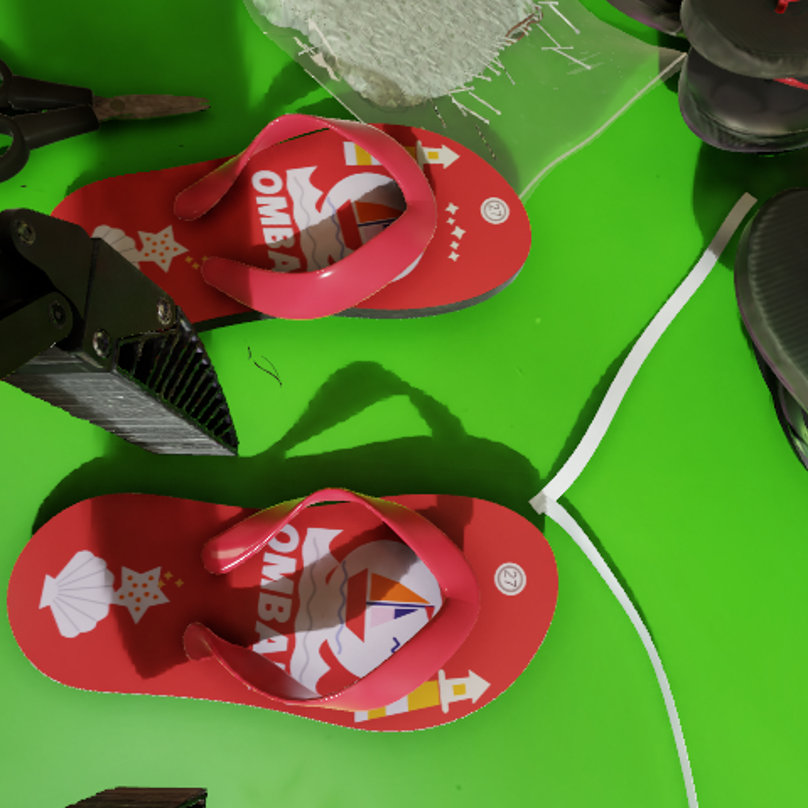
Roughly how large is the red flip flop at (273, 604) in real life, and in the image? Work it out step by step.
True span ≈ 17.1 cm
Endpoints: (8, 588), (551, 621)
Span in the image = sqrt((551 - 8)^2 + (621 - 588)^2) = 544 px
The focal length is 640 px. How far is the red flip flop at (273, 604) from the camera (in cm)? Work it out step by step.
Distance = focal length * true span / span in the image = 640 * 17.1 / 544 = 20.1 cm
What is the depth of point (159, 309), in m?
0.144
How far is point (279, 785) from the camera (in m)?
0.211
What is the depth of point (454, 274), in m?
0.242
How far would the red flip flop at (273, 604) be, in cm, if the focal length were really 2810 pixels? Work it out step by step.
Distance = focal length * true span / span in the image = 2810 * 17.1 / 544 = 88.3 cm
